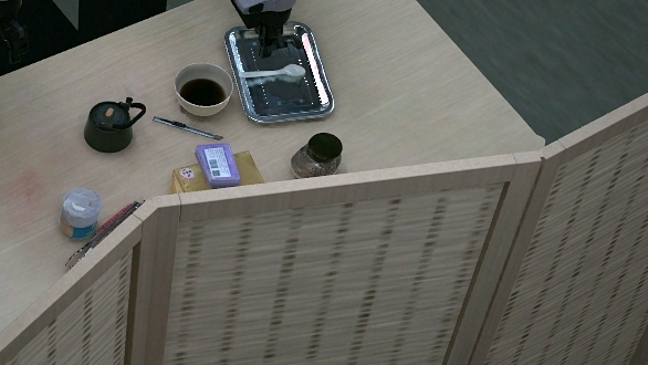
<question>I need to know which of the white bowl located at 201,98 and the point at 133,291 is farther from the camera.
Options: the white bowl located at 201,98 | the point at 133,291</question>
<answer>the white bowl located at 201,98</answer>
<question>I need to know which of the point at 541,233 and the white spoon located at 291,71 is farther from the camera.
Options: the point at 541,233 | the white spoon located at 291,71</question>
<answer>the white spoon located at 291,71</answer>
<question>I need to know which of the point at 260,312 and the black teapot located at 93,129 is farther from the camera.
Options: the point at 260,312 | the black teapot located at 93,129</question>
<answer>the black teapot located at 93,129</answer>
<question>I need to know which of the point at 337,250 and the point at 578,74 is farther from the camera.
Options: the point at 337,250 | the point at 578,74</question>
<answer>the point at 578,74</answer>
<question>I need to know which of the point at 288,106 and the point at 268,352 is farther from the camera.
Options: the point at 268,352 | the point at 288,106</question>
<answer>the point at 288,106</answer>
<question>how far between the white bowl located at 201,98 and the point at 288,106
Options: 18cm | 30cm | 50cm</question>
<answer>18cm</answer>
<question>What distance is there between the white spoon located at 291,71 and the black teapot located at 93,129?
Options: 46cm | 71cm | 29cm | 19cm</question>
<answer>46cm</answer>
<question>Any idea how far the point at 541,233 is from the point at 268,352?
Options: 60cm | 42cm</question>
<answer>42cm</answer>
